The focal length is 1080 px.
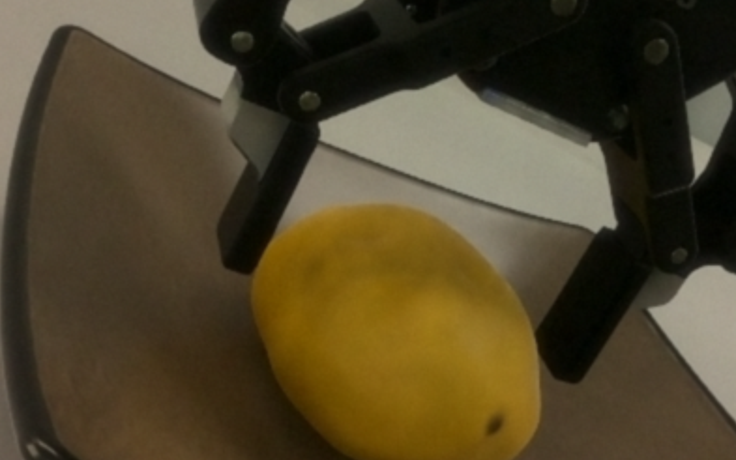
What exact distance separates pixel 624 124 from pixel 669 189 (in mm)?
19

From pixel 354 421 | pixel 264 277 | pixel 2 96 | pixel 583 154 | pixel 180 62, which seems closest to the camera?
pixel 354 421

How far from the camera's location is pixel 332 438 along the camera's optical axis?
24.7 centimetres

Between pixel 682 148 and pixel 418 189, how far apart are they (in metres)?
0.14

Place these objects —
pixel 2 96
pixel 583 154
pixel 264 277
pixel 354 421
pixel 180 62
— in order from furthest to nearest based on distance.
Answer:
pixel 583 154 → pixel 180 62 → pixel 2 96 → pixel 264 277 → pixel 354 421

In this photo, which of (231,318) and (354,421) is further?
(231,318)

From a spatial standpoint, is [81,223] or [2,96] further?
[2,96]

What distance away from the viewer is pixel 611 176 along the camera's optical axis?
27.4cm

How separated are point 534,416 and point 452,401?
0.03 meters

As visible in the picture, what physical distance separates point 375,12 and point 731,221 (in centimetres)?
10.7

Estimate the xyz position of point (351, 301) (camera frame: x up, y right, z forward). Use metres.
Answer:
(-0.016, -0.004, 0.242)

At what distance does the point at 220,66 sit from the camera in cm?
61.1

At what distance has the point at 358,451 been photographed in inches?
9.50

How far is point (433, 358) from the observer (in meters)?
0.23

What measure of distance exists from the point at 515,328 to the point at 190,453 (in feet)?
0.27

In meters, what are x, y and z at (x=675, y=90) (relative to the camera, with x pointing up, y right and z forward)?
(0.031, 0.069, 0.235)

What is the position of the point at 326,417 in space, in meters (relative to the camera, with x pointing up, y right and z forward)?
(-0.042, -0.009, 0.245)

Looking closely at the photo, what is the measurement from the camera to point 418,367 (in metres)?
0.23

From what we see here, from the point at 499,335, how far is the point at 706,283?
50.1cm

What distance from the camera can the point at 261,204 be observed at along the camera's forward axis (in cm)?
23.6

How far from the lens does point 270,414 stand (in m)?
0.27

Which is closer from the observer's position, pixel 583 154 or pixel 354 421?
pixel 354 421

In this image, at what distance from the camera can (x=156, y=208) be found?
11.81 inches
